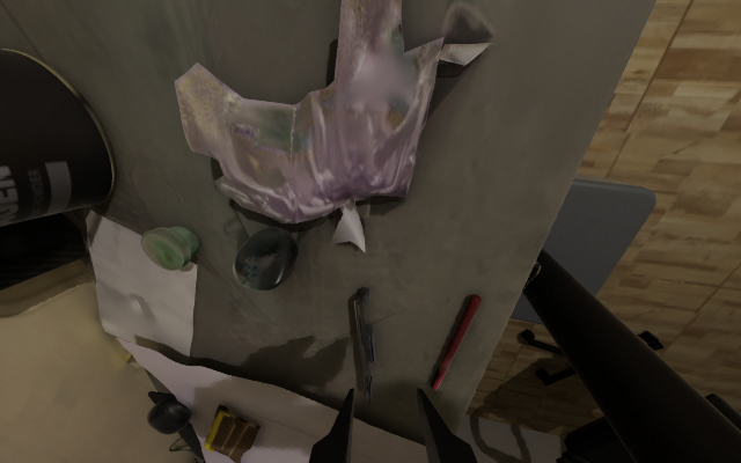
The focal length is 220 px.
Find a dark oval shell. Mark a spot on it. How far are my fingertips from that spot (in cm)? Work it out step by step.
Where the fingertips would meet: pixel (385, 390), depth ≈ 12.0 cm
Dark oval shell: pixel (257, 273), depth ≈ 17.8 cm
Forward = object depth - fingertip depth = 17.8 - 12.0 = 5.8 cm
Right of the fingertips ≈ -9.7 cm
Down from the fingertips ≈ -5.1 cm
Straight-line distance = √(forward² + right² + down²) = √(5.8² + (-9.7)² + (-5.1)²) = 12.4 cm
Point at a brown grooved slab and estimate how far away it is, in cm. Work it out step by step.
Pixel: (233, 428)
Edges: (210, 425), (253, 444)
Apparent size = √((253 - 210)² + (444 - 425)²) = 47 px
True size ≈ 7.7 cm
Distance from the camera = focal length · true size / apparent size = 220 · 7.7 / 47 = 36.0 cm
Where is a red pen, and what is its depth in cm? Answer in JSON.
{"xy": [462, 329], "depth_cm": 20.4}
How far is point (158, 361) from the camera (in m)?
0.297
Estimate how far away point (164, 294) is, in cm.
27.0
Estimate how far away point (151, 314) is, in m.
0.292
